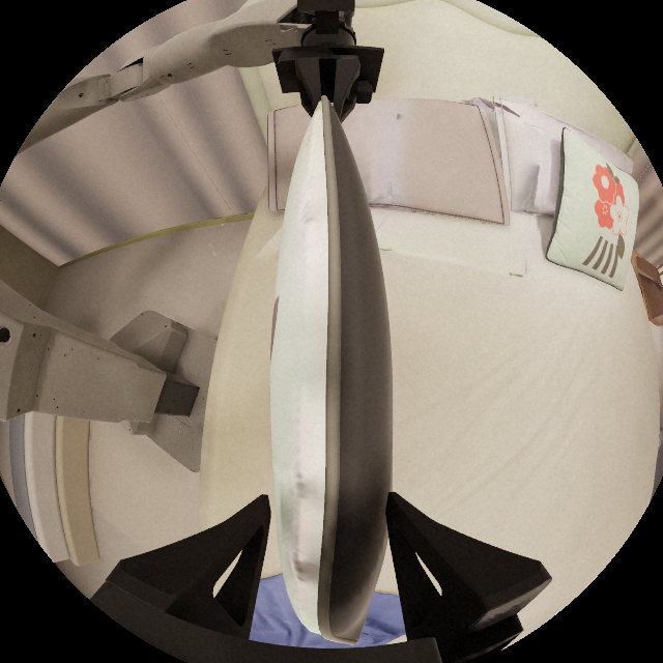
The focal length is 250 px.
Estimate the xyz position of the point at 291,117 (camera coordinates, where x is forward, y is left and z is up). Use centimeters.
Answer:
(55.7, 12.2, 65.3)

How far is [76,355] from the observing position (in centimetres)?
32.0

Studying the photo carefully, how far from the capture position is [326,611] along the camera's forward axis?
0.195 feet

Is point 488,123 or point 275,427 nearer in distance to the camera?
point 275,427

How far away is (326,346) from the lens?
3.69 inches

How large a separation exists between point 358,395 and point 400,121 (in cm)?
73.9

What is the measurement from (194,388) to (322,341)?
2.818 ft

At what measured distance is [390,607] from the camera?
0.948 ft

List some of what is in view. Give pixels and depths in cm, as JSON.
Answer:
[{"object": "cushion", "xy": [340, 560], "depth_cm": 7.1}]

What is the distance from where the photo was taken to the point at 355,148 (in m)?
0.528

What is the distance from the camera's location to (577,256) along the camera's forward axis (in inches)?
17.31

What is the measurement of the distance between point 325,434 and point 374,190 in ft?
2.088

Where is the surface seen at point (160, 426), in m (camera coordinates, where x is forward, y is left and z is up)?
(0.775, 0.679, -0.375)

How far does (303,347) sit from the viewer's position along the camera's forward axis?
0.100m

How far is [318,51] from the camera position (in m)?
0.120

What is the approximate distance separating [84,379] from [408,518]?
2.082 feet

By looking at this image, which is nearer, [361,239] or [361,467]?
[361,467]

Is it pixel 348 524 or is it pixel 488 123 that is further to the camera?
pixel 488 123
